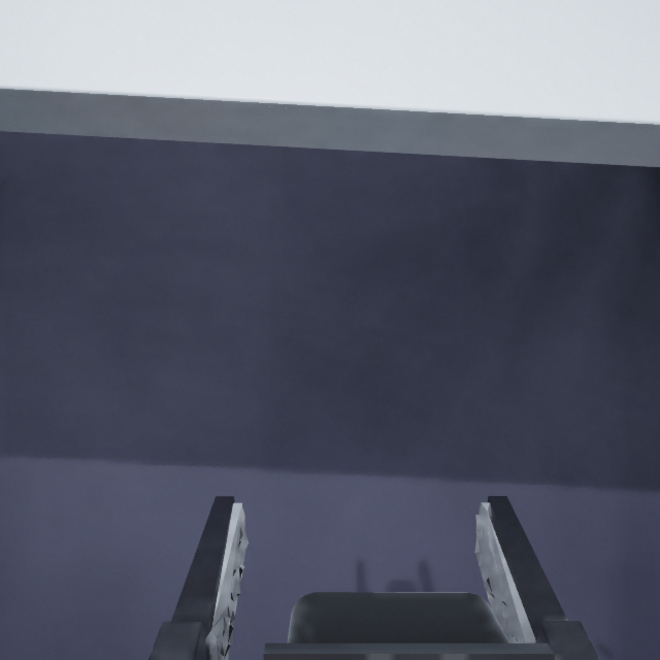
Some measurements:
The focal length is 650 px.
[request] Tell me how far it is between the spot at pixel (336, 444) and the spot at pixel (482, 279). Measure in centimetres. Use a full sentence.
[reply] The distance of the spot at pixel (336, 444) from the spot at pixel (482, 279) is about 30.2 centimetres.
[request] Find the depth of the spot at pixel (336, 444). Measure in centimetres. Use a full sentence.
[reply] The depth of the spot at pixel (336, 444) is 87.7 centimetres.
[request] So how far away from us is the spot at pixel (331, 398) in this picture in centimetres? Use a full sentence.
[reply] In this image, the depth of the spot at pixel (331, 398) is roughly 88.3 centimetres.
[request] Please identify which of the spot at pixel (285, 325) and the spot at pixel (208, 637) is nearest the camera. Use a full sentence.
[reply] Between the spot at pixel (285, 325) and the spot at pixel (208, 637), the one that comes first in depth is the spot at pixel (208, 637).
[request] Is the spot at pixel (482, 279) more distant from the camera than 60 centimetres?
[reply] Yes.
[request] What is the distance between the camera and the spot at pixel (203, 488) in centimetres? Use a full sentence.
[reply] As far as I can tell, the spot at pixel (203, 488) is 87.0 centimetres from the camera.
[request] So how far away from us is the spot at pixel (470, 317) in this picture in centimetres? Use a full sentence.
[reply] The spot at pixel (470, 317) lies at roughly 89.5 centimetres from the camera.
